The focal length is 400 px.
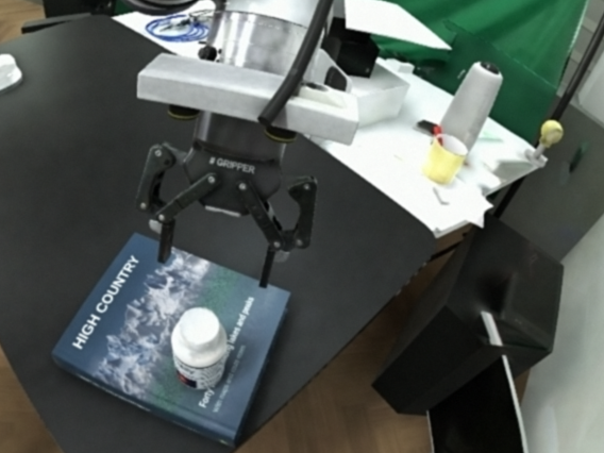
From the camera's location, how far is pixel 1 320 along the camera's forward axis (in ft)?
1.44

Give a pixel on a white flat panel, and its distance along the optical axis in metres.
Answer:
(366,10), 0.932 metres

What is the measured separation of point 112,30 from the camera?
3.650 ft

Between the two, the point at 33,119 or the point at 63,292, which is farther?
the point at 33,119

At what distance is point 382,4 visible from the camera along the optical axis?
102.5cm

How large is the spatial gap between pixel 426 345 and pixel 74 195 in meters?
0.88

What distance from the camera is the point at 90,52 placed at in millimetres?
984

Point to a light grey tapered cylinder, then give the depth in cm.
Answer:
[465, 117], 88.8 cm

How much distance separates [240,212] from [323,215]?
0.38 meters

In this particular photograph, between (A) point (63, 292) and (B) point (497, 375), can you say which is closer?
(A) point (63, 292)

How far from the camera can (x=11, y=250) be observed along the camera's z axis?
0.51 metres

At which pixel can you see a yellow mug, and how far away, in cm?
(436, 162), 86.3 cm

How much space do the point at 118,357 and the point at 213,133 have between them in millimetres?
287

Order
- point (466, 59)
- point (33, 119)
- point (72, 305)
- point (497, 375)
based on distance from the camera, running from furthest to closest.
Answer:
point (466, 59) → point (497, 375) → point (33, 119) → point (72, 305)

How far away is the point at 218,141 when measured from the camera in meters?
0.29

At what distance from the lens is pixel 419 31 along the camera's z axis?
3.003 ft

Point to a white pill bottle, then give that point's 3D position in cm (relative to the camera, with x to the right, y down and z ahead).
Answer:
(197, 375), at (-10.6, 14.8, 37.6)

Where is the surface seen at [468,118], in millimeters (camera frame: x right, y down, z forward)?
(393, -262, 886)

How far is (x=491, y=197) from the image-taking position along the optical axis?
1.42 meters

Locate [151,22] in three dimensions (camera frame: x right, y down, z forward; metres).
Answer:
(-0.517, -0.717, 1.223)

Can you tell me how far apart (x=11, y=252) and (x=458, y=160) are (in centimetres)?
87.8
